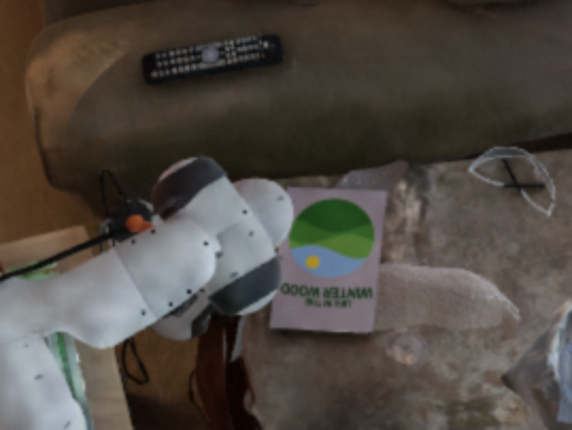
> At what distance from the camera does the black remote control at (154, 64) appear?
4.41 m, roughly.
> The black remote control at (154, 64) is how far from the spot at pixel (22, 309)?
0.68 m
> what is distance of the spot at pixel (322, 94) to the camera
4.42 m, roughly.
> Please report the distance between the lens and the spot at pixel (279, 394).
Looks like 4.40 m.
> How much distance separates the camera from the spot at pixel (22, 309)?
Depth: 3.84 m.
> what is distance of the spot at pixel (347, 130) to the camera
Its depth is about 4.44 m.
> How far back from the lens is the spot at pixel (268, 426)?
It's about 4.39 m away.
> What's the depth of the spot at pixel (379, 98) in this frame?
4.42 m.
